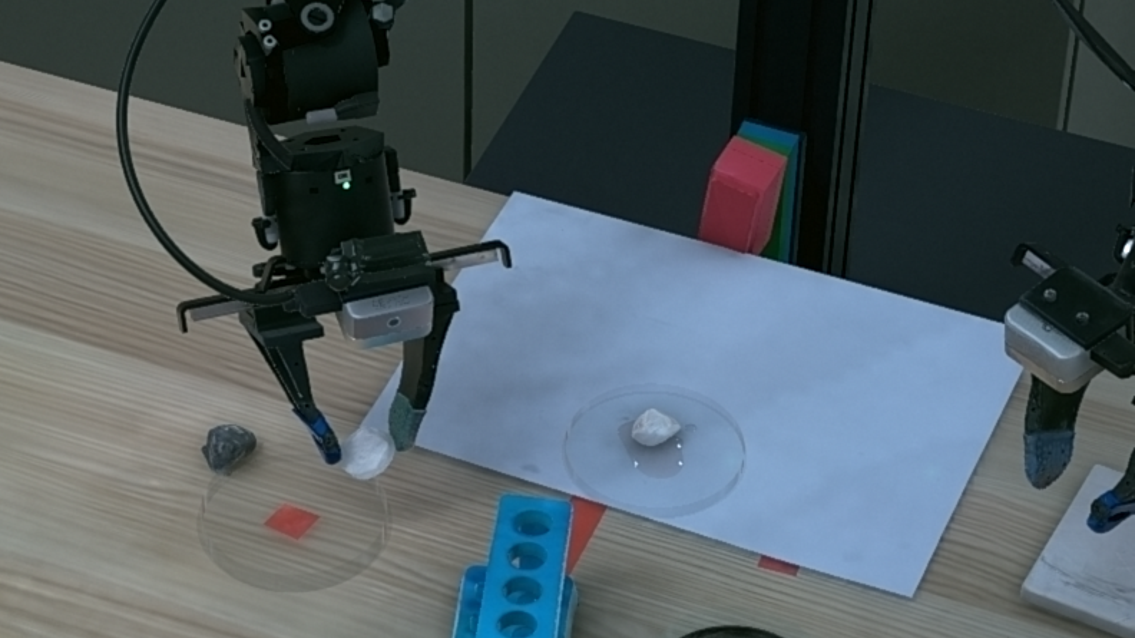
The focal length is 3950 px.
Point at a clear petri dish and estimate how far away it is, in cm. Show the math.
Location: (688, 460)
Edges: (561, 450), (746, 450)
Size in the image = 746 − 561 = 185 px
True size ≈ 9.4 cm
Depth = focal length × true size / size in the image = 3950 × 9.4 / 185 = 200.7 cm
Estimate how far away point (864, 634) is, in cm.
193.4
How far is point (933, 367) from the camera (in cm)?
207.0
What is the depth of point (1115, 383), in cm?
206.0
